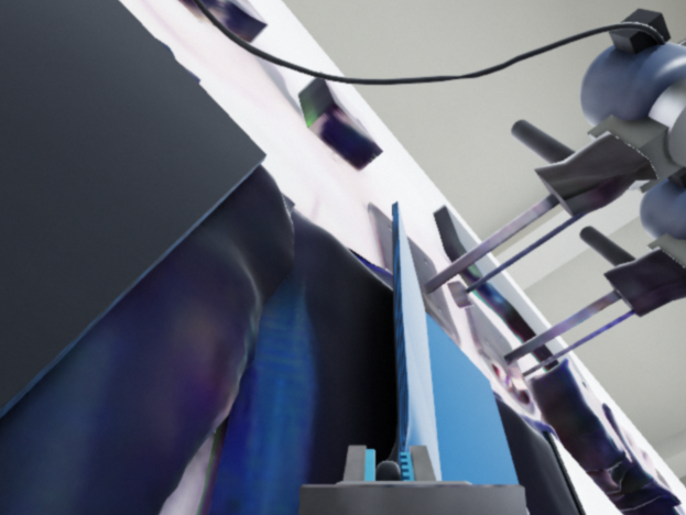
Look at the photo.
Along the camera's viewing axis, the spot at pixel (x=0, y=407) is 12.7 cm out.
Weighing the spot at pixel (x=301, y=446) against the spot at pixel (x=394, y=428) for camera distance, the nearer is the spot at pixel (x=301, y=446).
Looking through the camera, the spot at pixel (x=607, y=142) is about 50.0 cm away.
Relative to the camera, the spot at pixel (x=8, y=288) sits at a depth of 14.9 cm.
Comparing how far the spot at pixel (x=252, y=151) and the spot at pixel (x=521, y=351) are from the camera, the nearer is the spot at pixel (x=252, y=151).
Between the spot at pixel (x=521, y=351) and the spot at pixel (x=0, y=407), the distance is 72.9 cm.
